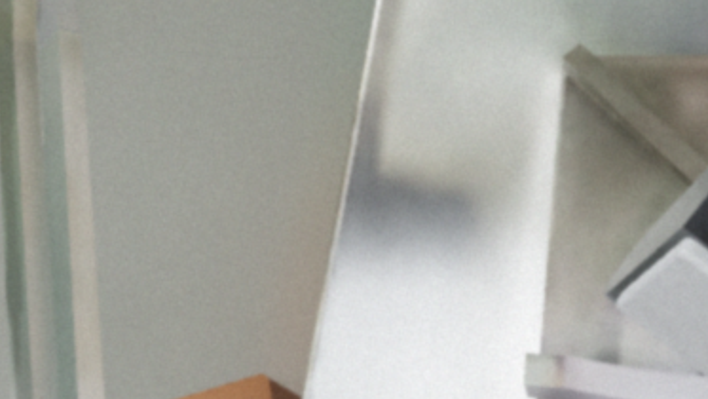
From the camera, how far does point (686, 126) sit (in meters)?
0.49

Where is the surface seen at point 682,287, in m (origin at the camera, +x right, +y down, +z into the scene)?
(0.041, 0.011, 0.119)

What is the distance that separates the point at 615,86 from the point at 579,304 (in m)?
0.12

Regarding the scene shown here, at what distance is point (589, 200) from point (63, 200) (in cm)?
32.0

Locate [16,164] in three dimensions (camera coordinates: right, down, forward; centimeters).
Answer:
(-8.5, -0.9, 24.4)

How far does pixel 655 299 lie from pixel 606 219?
373mm

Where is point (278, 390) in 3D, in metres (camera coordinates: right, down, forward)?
(-0.092, 0.231, 1.163)

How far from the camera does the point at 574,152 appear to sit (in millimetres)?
506

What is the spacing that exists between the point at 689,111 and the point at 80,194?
0.35m

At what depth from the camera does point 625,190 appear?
48.9cm

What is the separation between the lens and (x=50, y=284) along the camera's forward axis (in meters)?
0.23

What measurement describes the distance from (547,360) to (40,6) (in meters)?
0.28

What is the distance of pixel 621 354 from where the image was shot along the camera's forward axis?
18.06 inches

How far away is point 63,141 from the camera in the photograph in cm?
24.3

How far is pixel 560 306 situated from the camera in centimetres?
47.6

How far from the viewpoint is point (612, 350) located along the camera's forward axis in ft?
1.51

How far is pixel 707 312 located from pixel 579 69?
0.40 meters

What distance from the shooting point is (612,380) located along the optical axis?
0.43 meters
